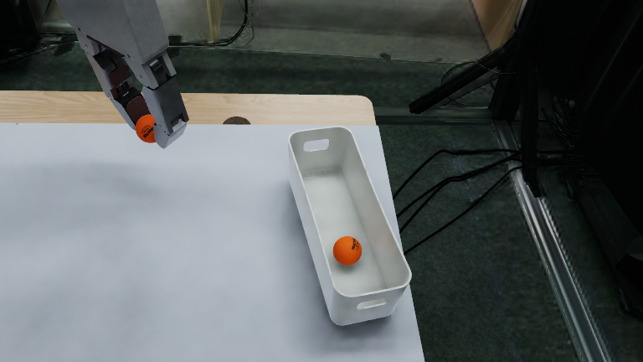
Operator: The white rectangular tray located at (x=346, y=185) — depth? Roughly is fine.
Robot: 0.9 m
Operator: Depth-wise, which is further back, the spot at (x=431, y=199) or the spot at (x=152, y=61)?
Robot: The spot at (x=431, y=199)
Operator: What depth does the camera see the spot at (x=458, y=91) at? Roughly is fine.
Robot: 2.1 m
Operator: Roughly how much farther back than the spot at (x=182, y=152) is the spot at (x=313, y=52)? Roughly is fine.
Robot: 1.4 m
